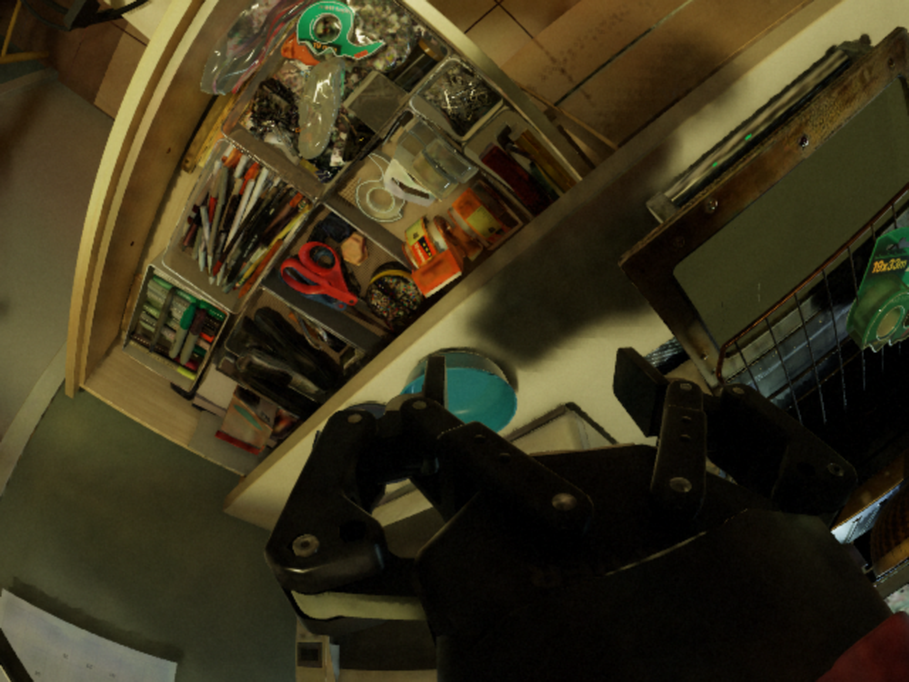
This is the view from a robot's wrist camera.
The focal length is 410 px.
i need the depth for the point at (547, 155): Around 41.1cm
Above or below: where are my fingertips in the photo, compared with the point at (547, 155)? Below
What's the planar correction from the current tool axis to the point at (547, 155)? 7.7cm right, 11.5cm up
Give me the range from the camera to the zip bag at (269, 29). Around 29.3cm
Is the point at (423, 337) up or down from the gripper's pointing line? Down
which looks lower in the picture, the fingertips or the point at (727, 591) The point at (727, 591)
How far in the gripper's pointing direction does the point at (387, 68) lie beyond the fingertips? Around 27.0cm
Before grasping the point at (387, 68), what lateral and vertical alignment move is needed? 9.3cm left, 20.4cm up
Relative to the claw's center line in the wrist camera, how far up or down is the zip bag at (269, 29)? 25.2cm up
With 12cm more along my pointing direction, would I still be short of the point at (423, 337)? Yes
